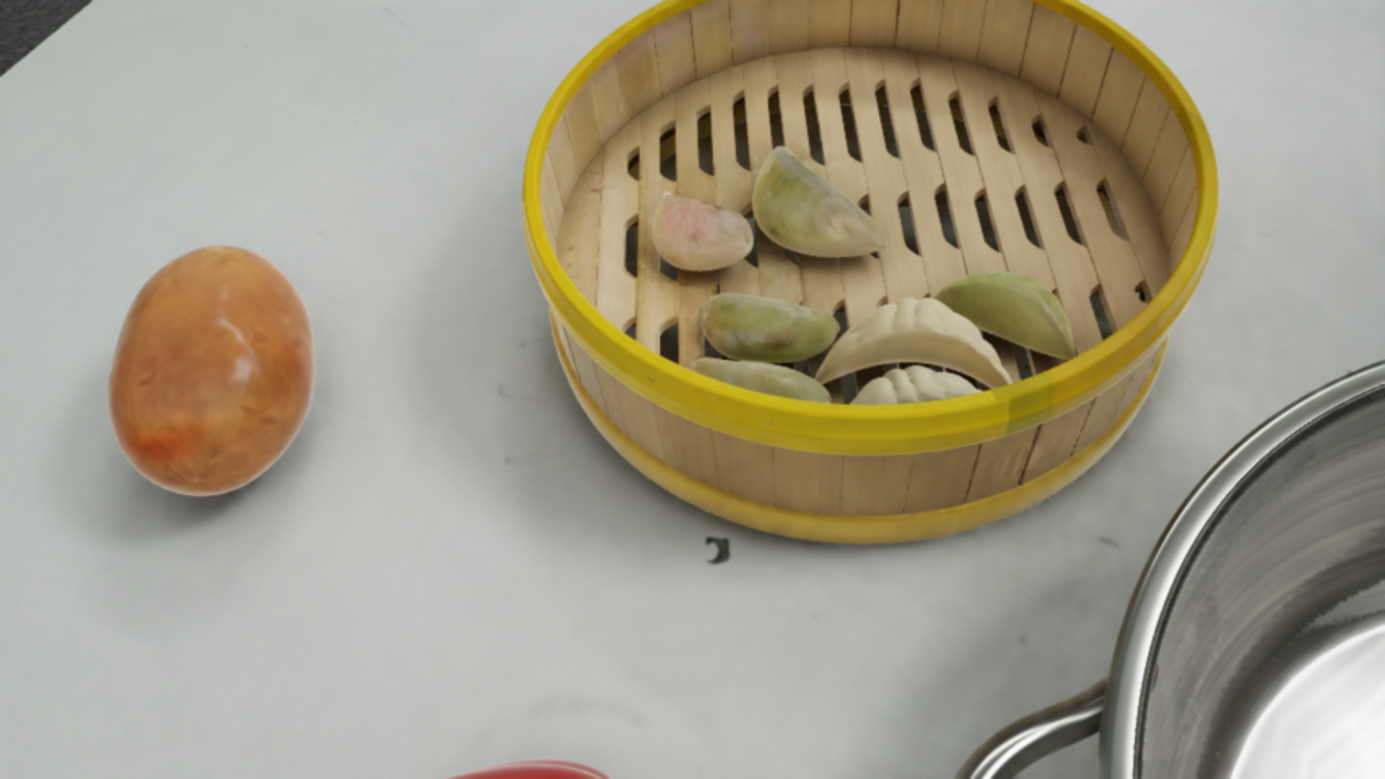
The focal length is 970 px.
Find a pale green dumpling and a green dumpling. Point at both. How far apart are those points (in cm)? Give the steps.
Pale green dumpling: at (793, 217), depth ~ 32.3 cm
Green dumpling: at (1002, 300), depth ~ 29.8 cm
Gap in the image plane ~ 6.8 cm
Depth gap = 32.3 - 29.8 = 2.5 cm
Total distance = sqrt(gap in the image plane**2 + depth gap**2) = sqrt(6.8**2 + 2.5**2) = 7.2 cm
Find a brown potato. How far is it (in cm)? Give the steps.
Pixel: (245, 340)
Edges: (174, 492), (254, 252)
Apparent size = sqrt((254 - 174)**2 + (492 - 252)**2) = 253 px
Real size ~ 8.5 cm
Depth = focal length * real size / apparent size = 970 * 8.5 / 253 = 32.6 cm
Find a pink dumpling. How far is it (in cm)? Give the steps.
Pixel: (709, 233)
Edges: (652, 224), (750, 250)
Apparent size = sqrt((750 - 652)**2 + (250 - 224)**2) = 101 px
Real size ~ 3.6 cm
Depth = focal length * real size / apparent size = 970 * 3.6 / 101 = 34.6 cm
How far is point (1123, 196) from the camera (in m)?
0.341
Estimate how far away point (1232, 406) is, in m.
0.318
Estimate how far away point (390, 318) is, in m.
0.375
